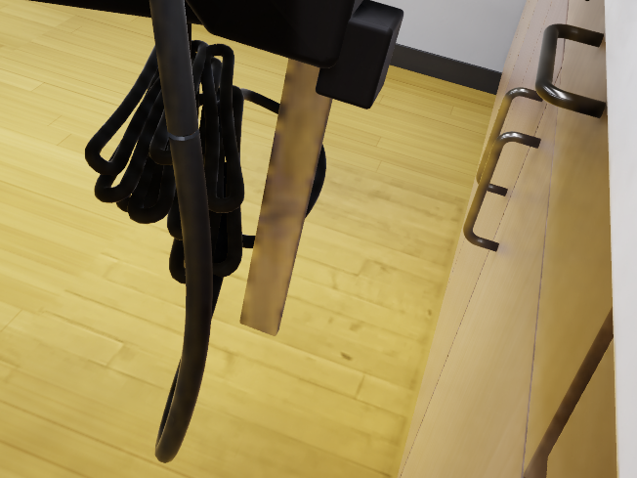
deeper object, the point at [573, 145] vs the point at [273, 398] - The point at [273, 398]
lens-to-point at [179, 151] distance - 13.7 cm
distance camera to the point at [109, 334] - 123.7 cm
